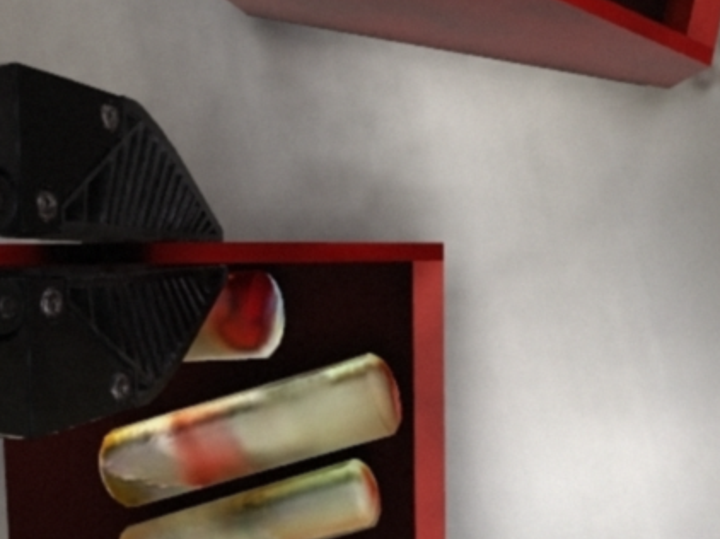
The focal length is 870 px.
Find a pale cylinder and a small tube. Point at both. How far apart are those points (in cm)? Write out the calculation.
Pale cylinder: at (323, 423), depth ≈ 20.7 cm
Small tube: at (352, 497), depth ≈ 21.1 cm
Gap in the image plane ≈ 1.9 cm
Depth gap = 21.1 - 20.7 = 0.4 cm
Straight-line distance = √(gap in the image plane² + depth gap²) = √(1.9² + 0.4²) = 1.9 cm
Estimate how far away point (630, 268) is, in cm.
24.5
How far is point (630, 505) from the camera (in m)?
0.251
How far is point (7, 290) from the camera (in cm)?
12.2
